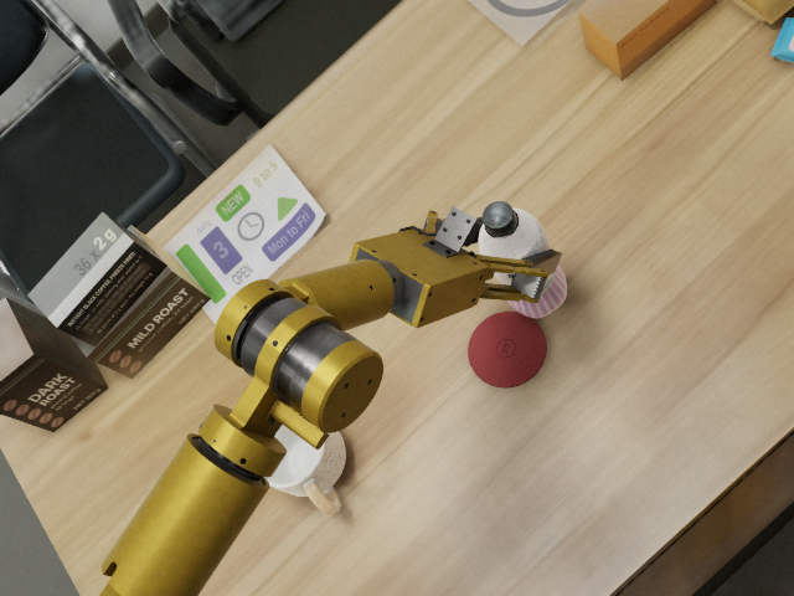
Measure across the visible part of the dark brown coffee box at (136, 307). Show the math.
Physical size ≈ 17.1 cm
Endpoints: (96, 362), (173, 257)
Apparent size = sqrt((173 - 96)^2 + (362 - 257)^2) = 130 px
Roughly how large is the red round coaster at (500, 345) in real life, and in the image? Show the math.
Physical size ≈ 9.1 cm
Endpoints: (478, 377), (535, 321)
Apparent size = sqrt((535 - 478)^2 + (377 - 321)^2) = 80 px
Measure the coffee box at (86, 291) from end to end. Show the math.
Physical size ≈ 13.9 cm
Endpoints: (55, 327), (136, 236)
Apparent size = sqrt((136 - 55)^2 + (327 - 236)^2) = 122 px
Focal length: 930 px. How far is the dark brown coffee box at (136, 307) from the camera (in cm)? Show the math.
Distance from the camera = focal length * physical size / apparent size = 930 * 17.1 / 130 = 122.3 cm
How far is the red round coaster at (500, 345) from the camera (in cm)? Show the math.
Distance from the camera = focal length * physical size / apparent size = 930 * 9.1 / 80 = 105.8 cm
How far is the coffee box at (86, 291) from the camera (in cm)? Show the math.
Distance from the camera = focal length * physical size / apparent size = 930 * 13.9 / 122 = 106.0 cm
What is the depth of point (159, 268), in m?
1.141
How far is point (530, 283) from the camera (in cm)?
85.9
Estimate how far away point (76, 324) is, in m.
1.094
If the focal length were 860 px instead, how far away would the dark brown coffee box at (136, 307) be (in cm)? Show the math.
Distance from the camera = focal length * physical size / apparent size = 860 * 17.1 / 130 = 113.1 cm
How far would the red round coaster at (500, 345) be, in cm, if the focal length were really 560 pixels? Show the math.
Distance from the camera = focal length * physical size / apparent size = 560 * 9.1 / 80 = 63.7 cm
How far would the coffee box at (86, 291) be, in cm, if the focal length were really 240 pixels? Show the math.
Distance from the camera = focal length * physical size / apparent size = 240 * 13.9 / 122 = 27.3 cm
